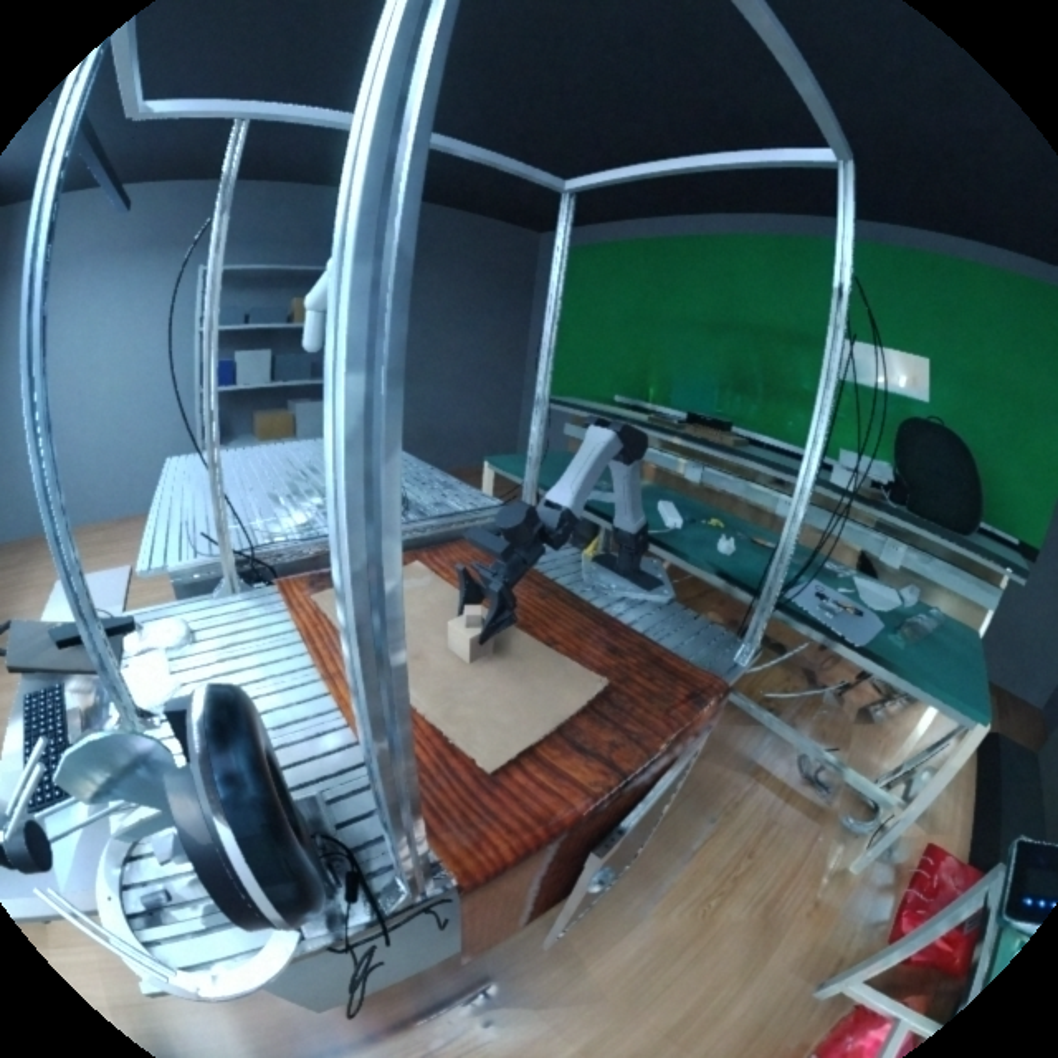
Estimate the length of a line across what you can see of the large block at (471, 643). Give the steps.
True size ≈ 8.4 cm
Edges: (458, 616), (479, 658)
Size in pixels = √((479 − 458)² + (658 − 616)²) = 47 px
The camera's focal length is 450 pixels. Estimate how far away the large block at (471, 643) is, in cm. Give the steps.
Depth = focal length × true size / size in pixels = 450 × 8.4 / 47 = 80.4 cm
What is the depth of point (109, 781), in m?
0.202
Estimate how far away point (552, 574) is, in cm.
113.2
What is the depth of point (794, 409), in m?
1.522
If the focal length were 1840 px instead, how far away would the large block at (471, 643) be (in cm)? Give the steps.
Depth = focal length × true size / size in pixels = 1840 × 8.4 / 47 = 328.9 cm
